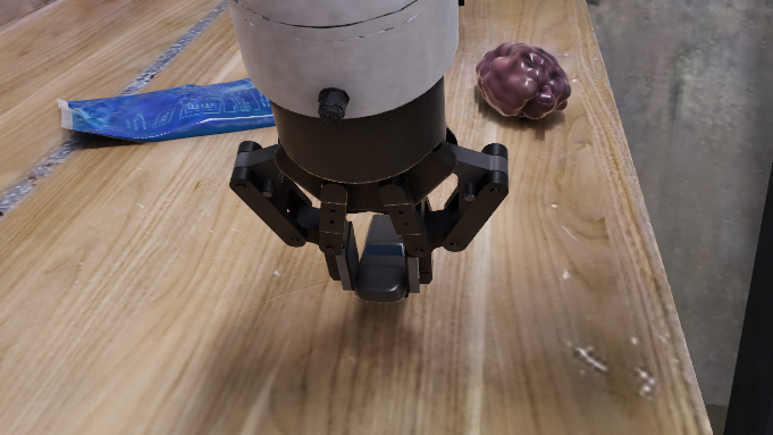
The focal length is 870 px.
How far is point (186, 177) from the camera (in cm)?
68.3
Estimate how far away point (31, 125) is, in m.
0.795
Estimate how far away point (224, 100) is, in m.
0.790
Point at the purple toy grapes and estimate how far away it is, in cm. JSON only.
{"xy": [526, 70], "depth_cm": 73.3}
